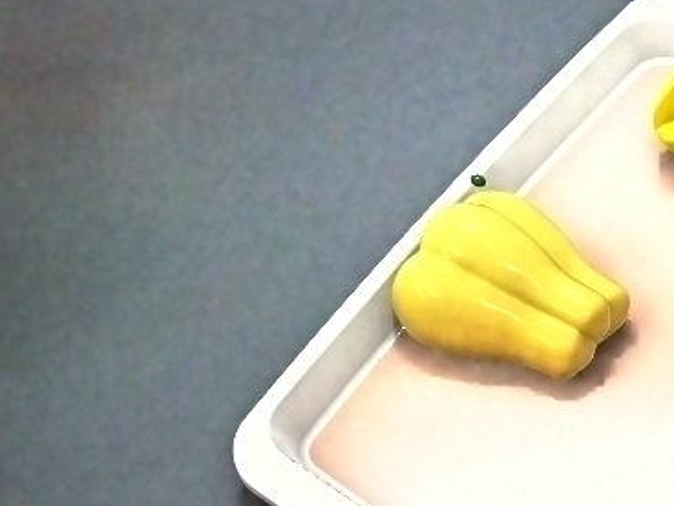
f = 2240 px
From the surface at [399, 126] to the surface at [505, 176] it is 4.6 centimeters.
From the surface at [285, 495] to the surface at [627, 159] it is 15.2 centimeters.
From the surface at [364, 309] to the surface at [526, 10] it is 14.2 centimeters.
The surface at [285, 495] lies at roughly 55.4 centimeters from the camera.
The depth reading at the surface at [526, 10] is 69.1 centimeters.
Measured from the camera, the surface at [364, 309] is 59.5 centimeters away.
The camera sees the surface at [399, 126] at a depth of 66.1 centimeters.
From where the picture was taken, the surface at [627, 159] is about 63.6 centimeters away.
